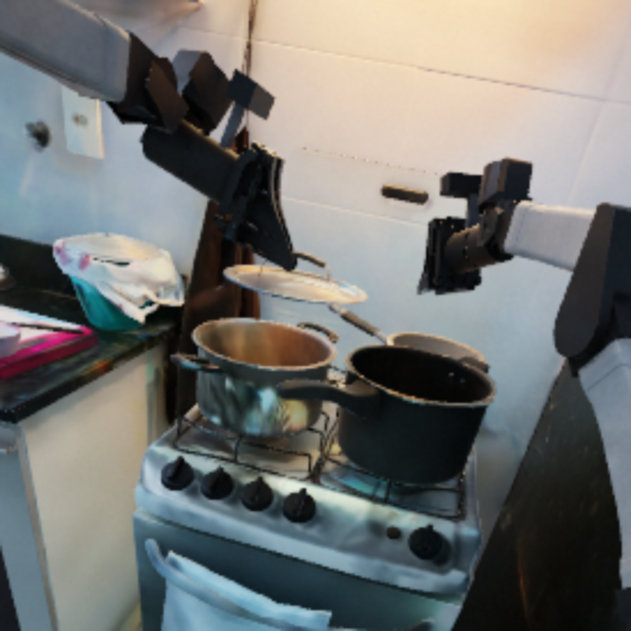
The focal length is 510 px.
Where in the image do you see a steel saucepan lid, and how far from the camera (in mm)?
[270,277], 694 mm

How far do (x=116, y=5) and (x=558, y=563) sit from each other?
4.226 feet

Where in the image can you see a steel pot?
[259,358]

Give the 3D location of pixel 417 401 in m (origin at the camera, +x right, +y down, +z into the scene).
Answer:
(0.126, 0.119, 0.623)

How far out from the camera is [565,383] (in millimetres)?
1051

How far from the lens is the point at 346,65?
111.9cm

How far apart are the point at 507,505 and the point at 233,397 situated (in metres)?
0.808

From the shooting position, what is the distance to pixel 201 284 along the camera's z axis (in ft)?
3.811

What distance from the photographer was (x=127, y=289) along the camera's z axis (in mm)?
1074

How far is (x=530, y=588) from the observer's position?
2.714ft

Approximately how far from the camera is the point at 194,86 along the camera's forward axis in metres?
0.668

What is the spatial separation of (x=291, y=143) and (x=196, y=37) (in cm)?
24.0

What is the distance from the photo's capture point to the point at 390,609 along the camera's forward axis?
0.613m

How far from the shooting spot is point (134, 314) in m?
1.059

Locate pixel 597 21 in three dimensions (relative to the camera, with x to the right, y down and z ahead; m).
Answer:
(0.458, -0.422, 1.016)

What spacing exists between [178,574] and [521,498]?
79.5cm
